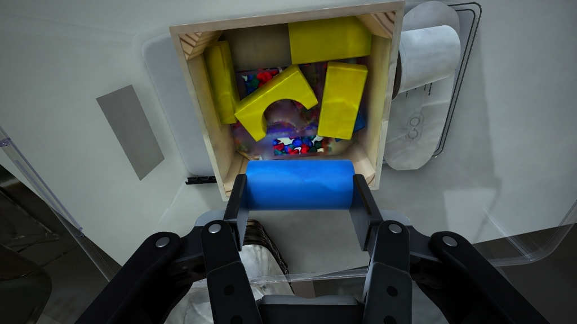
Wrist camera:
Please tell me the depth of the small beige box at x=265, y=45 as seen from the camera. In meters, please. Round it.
0.20m
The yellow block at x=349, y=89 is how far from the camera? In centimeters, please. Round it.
18cm
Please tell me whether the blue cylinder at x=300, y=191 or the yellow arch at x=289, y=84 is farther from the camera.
the yellow arch
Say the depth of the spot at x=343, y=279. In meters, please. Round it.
0.73m
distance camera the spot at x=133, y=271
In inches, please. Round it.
3in
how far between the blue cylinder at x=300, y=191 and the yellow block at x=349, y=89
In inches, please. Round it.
4in
